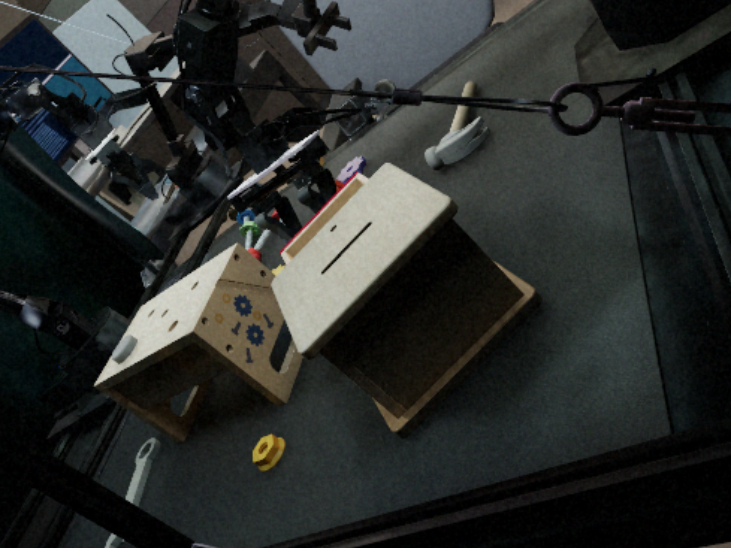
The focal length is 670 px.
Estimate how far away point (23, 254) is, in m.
1.258
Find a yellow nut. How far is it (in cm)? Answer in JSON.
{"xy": [263, 451], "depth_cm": 63.6}
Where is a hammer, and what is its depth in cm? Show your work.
Position in the image: (461, 136)
Edge pixels: (429, 165), (472, 122)
Apparent span = √((472 − 429)² + (165 − 122)²) = 61 px
Actual span ≈ 6.6 cm
Depth = focal length × actual span ÷ apparent span = 670 × 6.6 ÷ 61 = 72.5 cm
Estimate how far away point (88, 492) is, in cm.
50.2
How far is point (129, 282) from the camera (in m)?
1.430
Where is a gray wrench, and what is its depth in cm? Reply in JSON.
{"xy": [153, 450], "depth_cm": 84.0}
